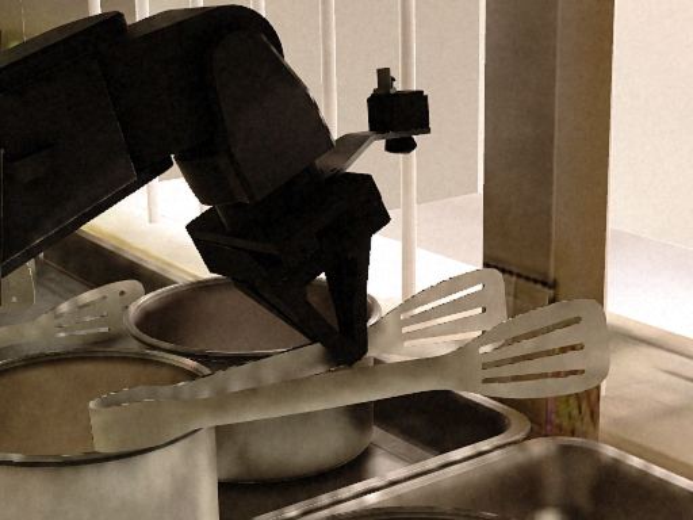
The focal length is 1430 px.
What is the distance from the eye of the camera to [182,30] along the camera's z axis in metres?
0.669

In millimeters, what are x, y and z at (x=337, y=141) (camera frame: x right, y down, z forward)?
(-5, -64, 771)

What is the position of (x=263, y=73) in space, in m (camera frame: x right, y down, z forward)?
(-0.040, -0.089, 0.686)

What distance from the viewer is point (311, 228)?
69.5 cm

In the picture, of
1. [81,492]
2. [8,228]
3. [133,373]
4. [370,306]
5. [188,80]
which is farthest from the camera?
[370,306]

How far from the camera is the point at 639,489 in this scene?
85.4cm

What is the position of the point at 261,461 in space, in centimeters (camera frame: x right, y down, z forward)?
(-5.5, 13.0, 92.7)

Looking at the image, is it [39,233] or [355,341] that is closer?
[39,233]

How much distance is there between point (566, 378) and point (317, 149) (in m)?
0.172

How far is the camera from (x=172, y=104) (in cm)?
67.1

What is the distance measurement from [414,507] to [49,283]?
0.761 metres

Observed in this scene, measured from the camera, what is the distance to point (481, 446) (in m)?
0.892

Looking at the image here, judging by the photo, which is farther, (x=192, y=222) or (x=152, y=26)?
(x=192, y=222)

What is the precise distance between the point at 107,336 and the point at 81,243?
21.6cm

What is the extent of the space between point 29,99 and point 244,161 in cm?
12.4

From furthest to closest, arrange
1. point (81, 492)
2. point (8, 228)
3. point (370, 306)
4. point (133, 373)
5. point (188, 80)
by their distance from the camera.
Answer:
point (370, 306)
point (133, 373)
point (81, 492)
point (188, 80)
point (8, 228)

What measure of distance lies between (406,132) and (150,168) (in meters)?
0.158

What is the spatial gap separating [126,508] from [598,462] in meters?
0.295

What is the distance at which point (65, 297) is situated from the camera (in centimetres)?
133.2

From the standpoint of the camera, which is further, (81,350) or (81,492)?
(81,350)

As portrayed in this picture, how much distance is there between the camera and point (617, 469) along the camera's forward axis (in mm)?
868

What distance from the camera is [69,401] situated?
0.909 m

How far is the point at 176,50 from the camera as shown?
66.9cm
